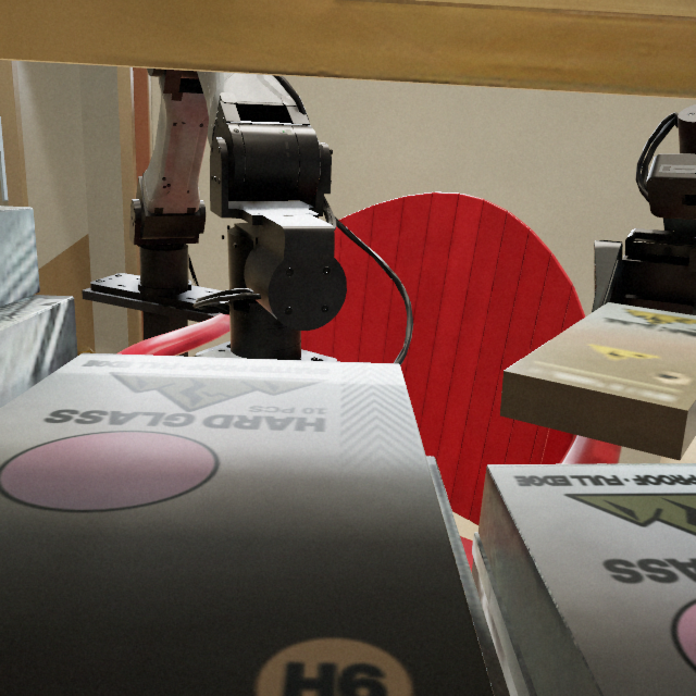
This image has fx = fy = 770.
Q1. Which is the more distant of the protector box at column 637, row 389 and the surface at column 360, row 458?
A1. the protector box at column 637, row 389

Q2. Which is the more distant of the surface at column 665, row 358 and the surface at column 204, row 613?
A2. the surface at column 665, row 358

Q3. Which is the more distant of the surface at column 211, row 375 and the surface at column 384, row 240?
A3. the surface at column 384, row 240

